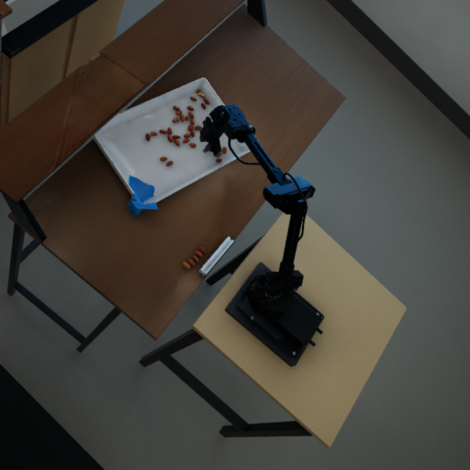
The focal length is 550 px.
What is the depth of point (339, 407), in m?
1.43
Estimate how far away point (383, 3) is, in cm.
283.5
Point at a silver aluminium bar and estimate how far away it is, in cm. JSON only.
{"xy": [211, 263], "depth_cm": 136.9}
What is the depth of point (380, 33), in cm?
295.2
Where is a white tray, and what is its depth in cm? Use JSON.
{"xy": [129, 134], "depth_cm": 141.1}
